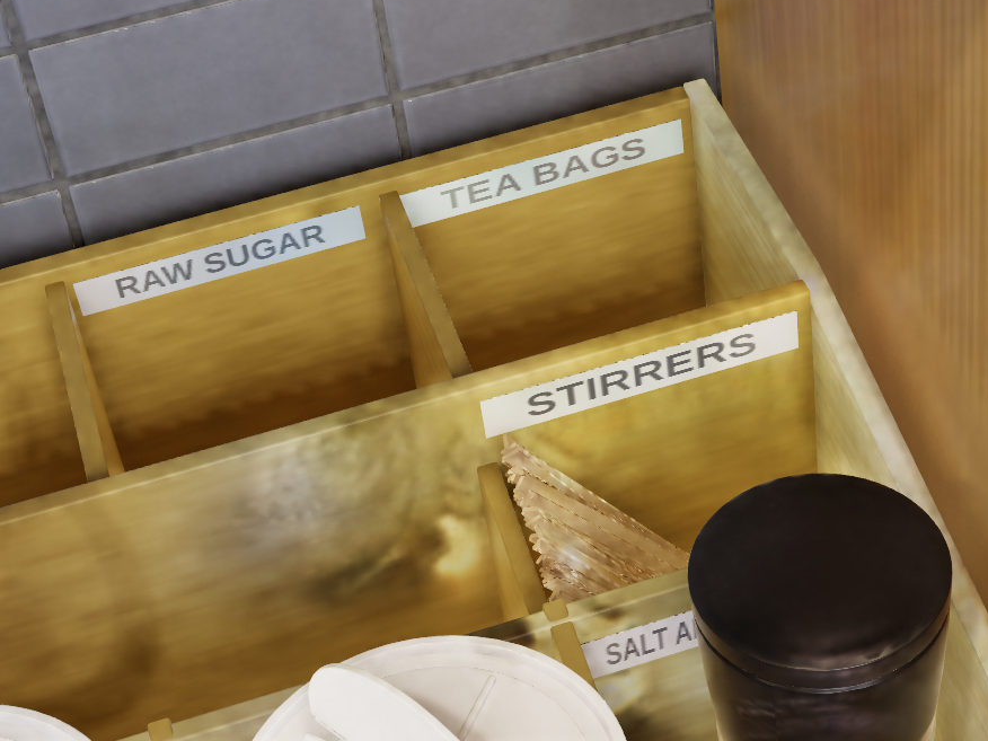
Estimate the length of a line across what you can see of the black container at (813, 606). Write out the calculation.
Real span ≈ 5.6 cm
Edge pixels: (691, 606), (949, 606)
Span in the image = 949 − 691 = 258 px
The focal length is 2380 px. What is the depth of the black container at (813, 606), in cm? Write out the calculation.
Distance = focal length × real span ÷ span in the image = 2380 × 5.6 ÷ 258 = 51.7 cm
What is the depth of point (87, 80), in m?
0.66
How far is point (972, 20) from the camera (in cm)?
49.1
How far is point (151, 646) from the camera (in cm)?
63.0
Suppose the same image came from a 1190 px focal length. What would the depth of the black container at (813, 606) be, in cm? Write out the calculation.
Distance = focal length × real span ÷ span in the image = 1190 × 5.6 ÷ 258 = 25.8 cm
